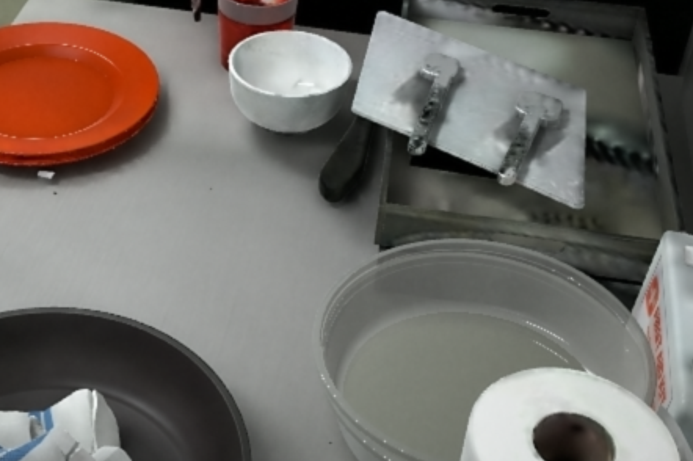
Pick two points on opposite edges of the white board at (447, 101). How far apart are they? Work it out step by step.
True size ≈ 23.2 cm
Edge pixels: (362, 68), (584, 155)
Apparent size = √((584 - 362)² + (155 - 68)²) = 238 px
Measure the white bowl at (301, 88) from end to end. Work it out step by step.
True size ≈ 12.4 cm
Edge pixels: (230, 83), (349, 83)
Apparent size = 349 - 230 = 119 px
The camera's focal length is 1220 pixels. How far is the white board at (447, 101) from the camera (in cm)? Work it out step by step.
Distance from the camera = focal length · true size / apparent size = 1220 · 23.2 / 238 = 118.9 cm
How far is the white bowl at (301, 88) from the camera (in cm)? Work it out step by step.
Distance from the camera = focal length · true size / apparent size = 1220 · 12.4 / 119 = 127.1 cm
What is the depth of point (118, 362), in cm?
101.4
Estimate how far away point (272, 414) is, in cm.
100.1
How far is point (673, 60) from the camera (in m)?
1.462
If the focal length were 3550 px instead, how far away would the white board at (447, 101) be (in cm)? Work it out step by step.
Distance from the camera = focal length · true size / apparent size = 3550 · 23.2 / 238 = 346.1 cm
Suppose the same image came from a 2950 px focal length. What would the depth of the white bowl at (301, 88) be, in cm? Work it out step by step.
Distance from the camera = focal length · true size / apparent size = 2950 · 12.4 / 119 = 307.4 cm
